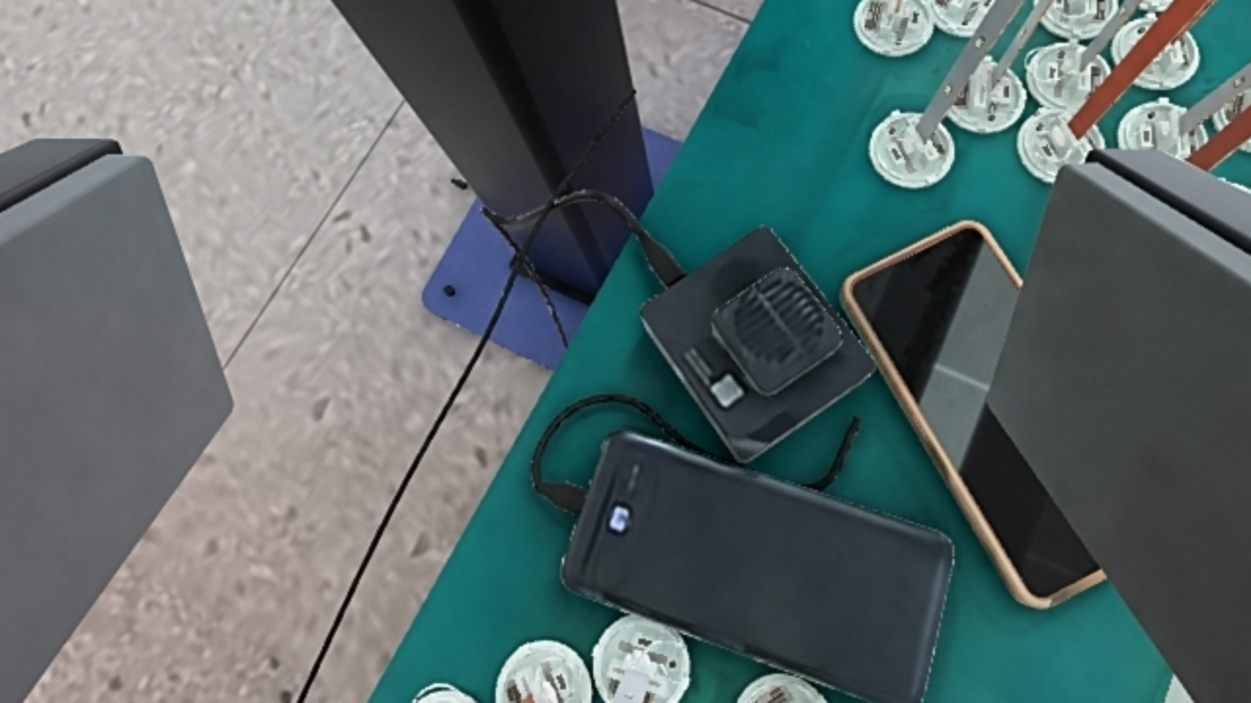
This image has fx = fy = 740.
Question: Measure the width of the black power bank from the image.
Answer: 7.4 centimeters

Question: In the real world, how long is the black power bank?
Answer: 15.6 centimeters

